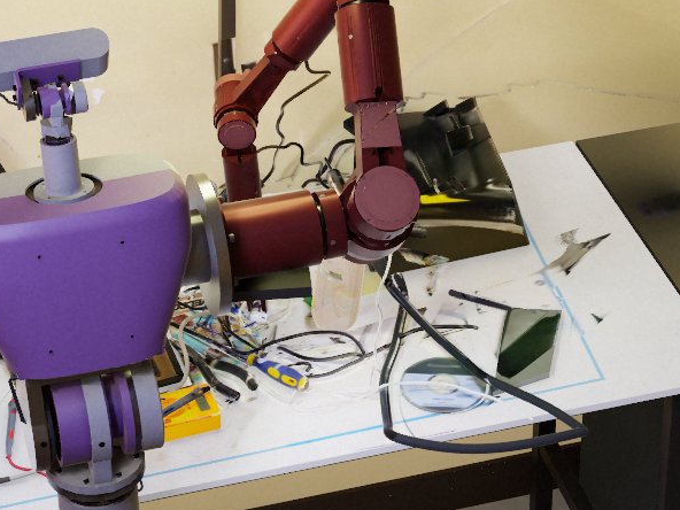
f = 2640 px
**camera to the black-handled pliers located at (x=245, y=373) distance pls
[centimeters]**
363

**camera to the blue yellow screwdriver located at (x=286, y=372) distance pls
[centimeters]**
361

**camera to the green grey slab located at (x=522, y=353) distance pls
[centimeters]**
367

**camera to the spot at (x=29, y=439) distance pls
[centimeters]**
322

